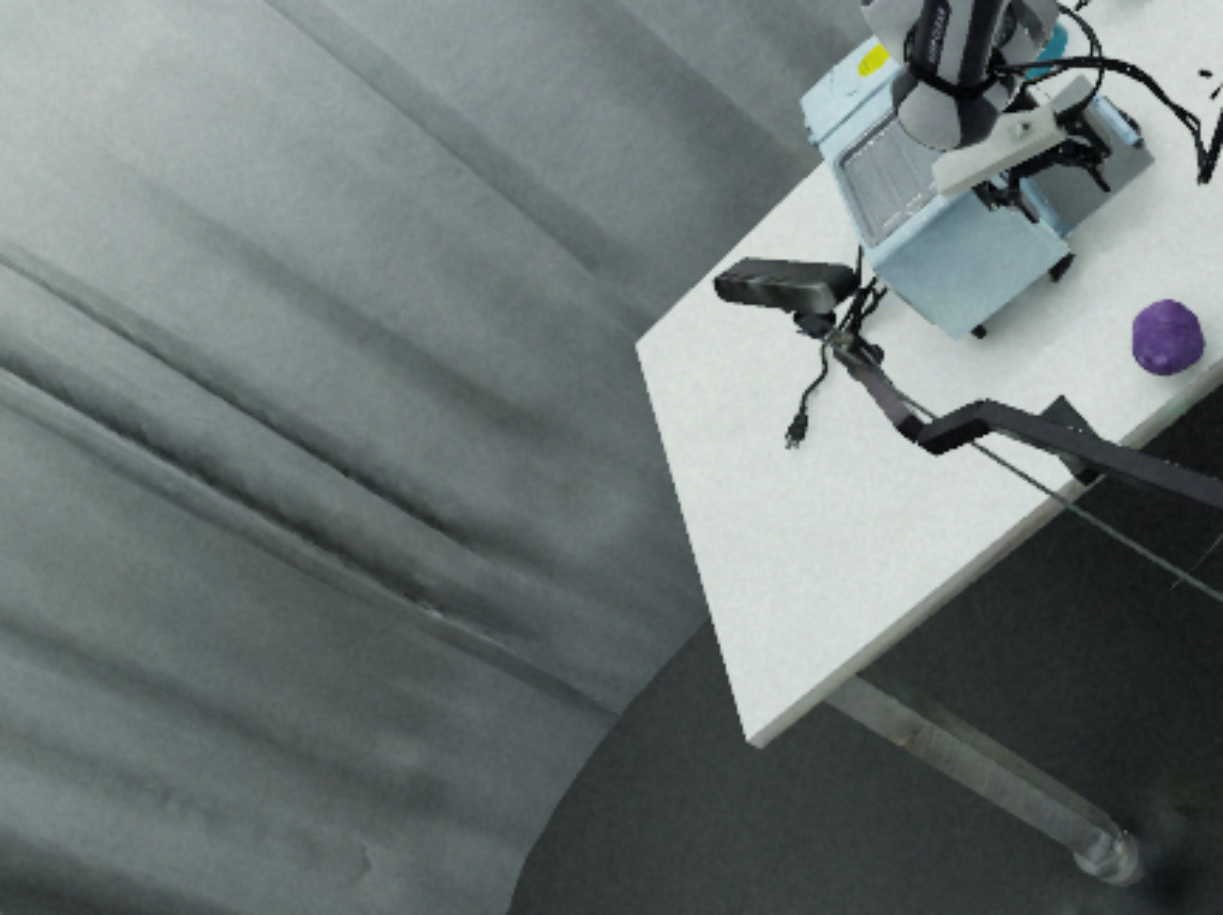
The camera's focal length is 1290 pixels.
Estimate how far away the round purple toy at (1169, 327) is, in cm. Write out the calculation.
Physical size ≈ 8.5 cm
Edges: (1169, 299), (1169, 375)
Size in the image = 375 - 299 = 76 px
Distance from the camera = focal length * physical size / size in the image = 1290 * 8.5 / 76 = 144.3 cm
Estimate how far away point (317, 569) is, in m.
2.645
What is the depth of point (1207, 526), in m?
2.170
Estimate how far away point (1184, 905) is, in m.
1.867
